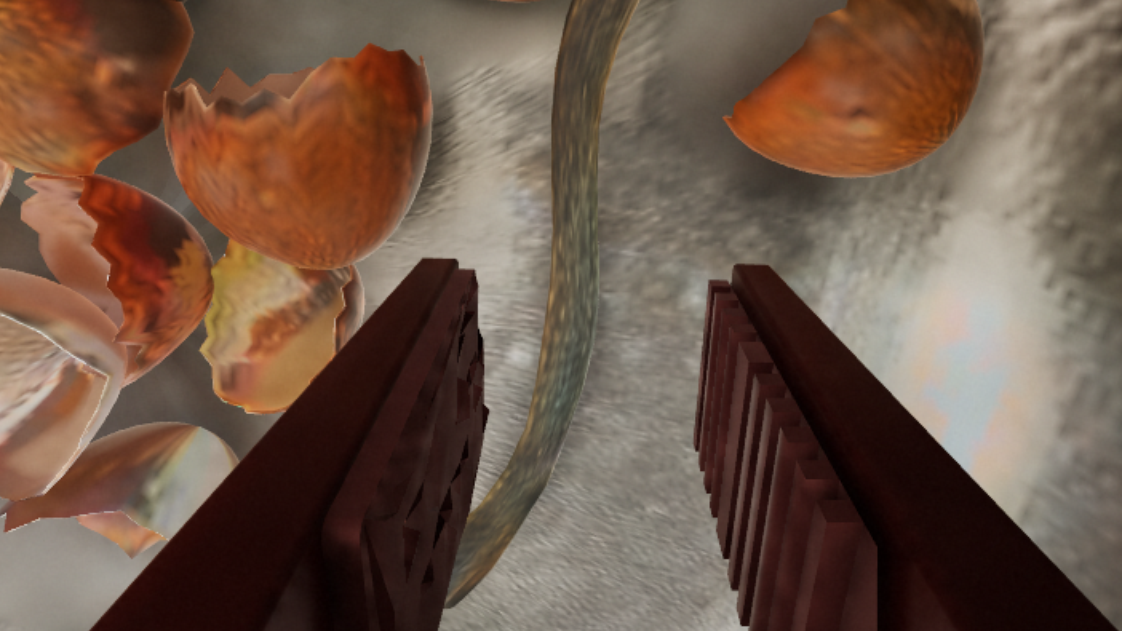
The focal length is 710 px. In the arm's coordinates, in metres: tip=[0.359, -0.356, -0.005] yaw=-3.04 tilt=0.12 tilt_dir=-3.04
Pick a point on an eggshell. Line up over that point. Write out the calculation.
Eggshell: pixel (122, 272)
Spot straight below the gripper: (541, 193)
Offset right in the picture: about -0.073 m
Offset up in the picture: about -0.007 m
Picture right, in the arm's axes = (cos(yaw), sin(yaw)) = (cos(-3.04), sin(-3.04)) = (-0.995, -0.101)
Picture up, in the arm's axes = (-sin(yaw), cos(yaw)) = (0.101, -0.995)
Move = offset right * picture right + offset up * picture up = -0.073 * (-0.995, -0.101) + (-0.007) * (0.101, -0.995) = (0.072, 0.014) m
Goal = tip + move = (0.359, -0.356) + (0.072, 0.014) = (0.431, -0.342) m
Distance to move = sqrt(0.072^2 + 0.014^2) = 0.073 m
Lined up before moving (within 0.02 m)? 0.073 >= 0.02, so no
